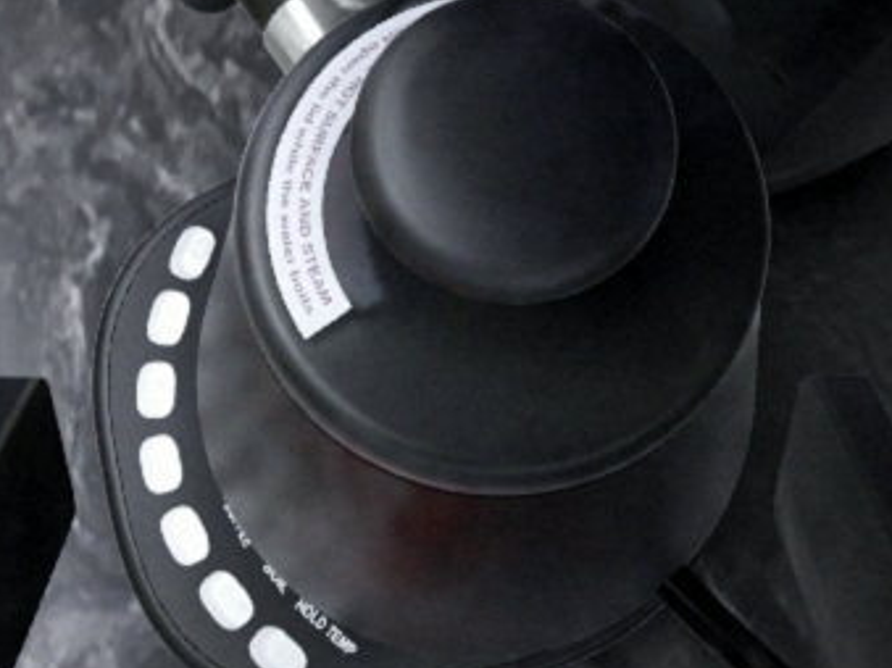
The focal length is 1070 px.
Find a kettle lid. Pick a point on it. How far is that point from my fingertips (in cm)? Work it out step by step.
Where the fingertips would meet: at (425, 379), depth ≈ 13.9 cm
Kettle lid: at (585, 282), depth ≈ 11.5 cm
Ahead = object depth − fingertip depth = 11.5 − 13.9 = -2.4 cm
Right of the fingertips ≈ 1.7 cm
Down from the fingertips ≈ -1.3 cm
Distance = √(ahead² + right² + down²) = √((-2.4)² + 1.7² + (-1.3)²) = 3.2 cm
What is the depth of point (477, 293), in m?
0.115
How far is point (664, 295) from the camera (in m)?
0.141
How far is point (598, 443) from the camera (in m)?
0.137
